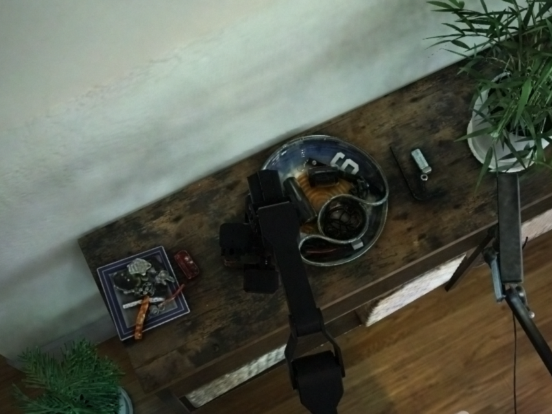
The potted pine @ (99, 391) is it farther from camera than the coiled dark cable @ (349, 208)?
yep

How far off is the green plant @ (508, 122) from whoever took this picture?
The camera is 1.44 m from the green plant @ (508, 122).

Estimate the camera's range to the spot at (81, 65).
1.06 m.

